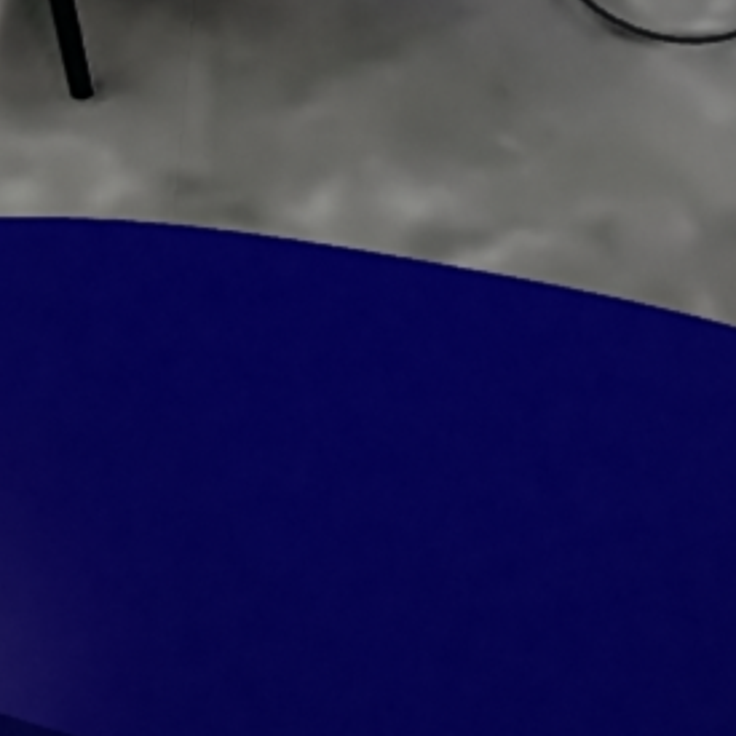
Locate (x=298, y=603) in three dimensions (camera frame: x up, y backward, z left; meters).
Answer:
(-0.006, -0.039, 0.002)

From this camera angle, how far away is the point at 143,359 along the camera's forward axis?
4.5 centimetres

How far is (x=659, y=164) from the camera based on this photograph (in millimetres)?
1224

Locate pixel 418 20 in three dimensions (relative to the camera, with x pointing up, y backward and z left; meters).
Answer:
(0.345, -1.383, -0.050)

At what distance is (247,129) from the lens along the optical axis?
4.238ft

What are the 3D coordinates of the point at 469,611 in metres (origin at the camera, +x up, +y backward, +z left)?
(-0.006, -0.038, -0.003)

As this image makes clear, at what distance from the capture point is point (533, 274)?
1.15 m

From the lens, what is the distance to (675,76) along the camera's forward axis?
4.267ft

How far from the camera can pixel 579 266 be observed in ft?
3.78

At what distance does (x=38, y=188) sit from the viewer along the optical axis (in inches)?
49.58

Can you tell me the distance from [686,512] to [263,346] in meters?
0.01

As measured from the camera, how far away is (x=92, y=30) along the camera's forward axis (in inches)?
55.34

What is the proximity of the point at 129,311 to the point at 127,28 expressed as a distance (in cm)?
141.9

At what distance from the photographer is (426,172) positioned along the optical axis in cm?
123.8

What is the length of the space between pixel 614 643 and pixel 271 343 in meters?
0.01

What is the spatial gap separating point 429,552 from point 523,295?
10 millimetres
